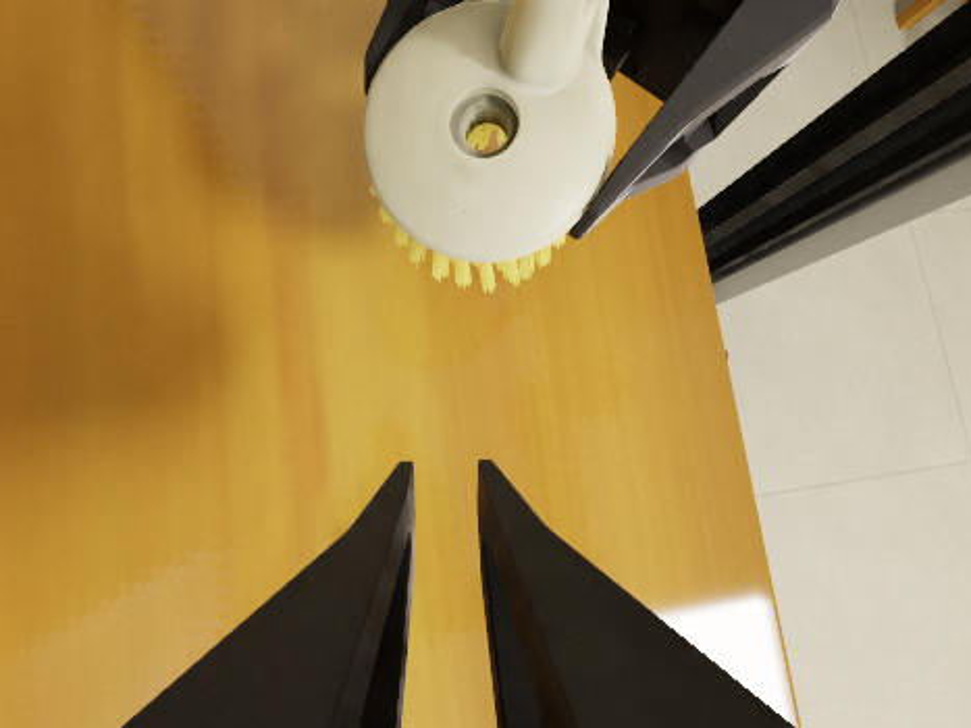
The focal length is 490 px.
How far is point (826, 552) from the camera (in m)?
1.034
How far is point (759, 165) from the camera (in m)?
0.506
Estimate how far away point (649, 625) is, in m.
0.053
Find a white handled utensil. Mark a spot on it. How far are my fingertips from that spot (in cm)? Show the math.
Where the fingertips would meet: pixel (446, 481), depth ≈ 11.3 cm
White handled utensil: pixel (454, 57), depth ≈ 11.9 cm
Forward = object depth - fingertip depth = 11.9 - 11.3 = 0.6 cm
Right of the fingertips ≈ 0.2 cm
Down from the fingertips ≈ -10.2 cm
Straight-line distance = sqrt(forward^2 + right^2 + down^2) = sqrt(0.6^2 + 0.2^2 + (-10.2)^2) = 10.2 cm
